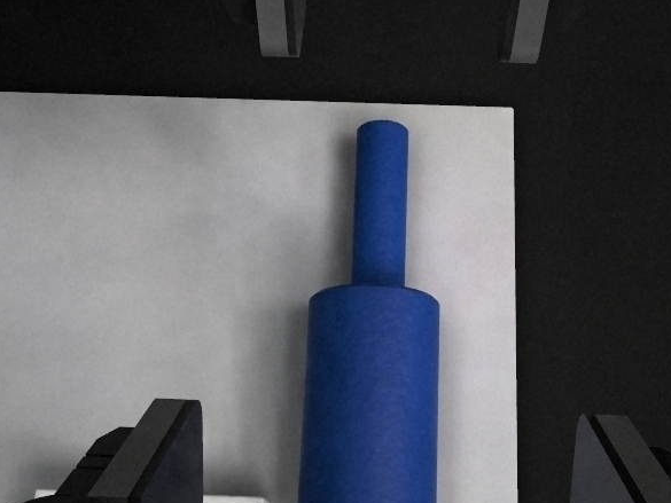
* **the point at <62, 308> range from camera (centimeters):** 25.5
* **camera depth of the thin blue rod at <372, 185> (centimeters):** 24.9
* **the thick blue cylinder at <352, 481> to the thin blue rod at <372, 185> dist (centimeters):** 8.1
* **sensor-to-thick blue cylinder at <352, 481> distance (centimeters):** 20.6
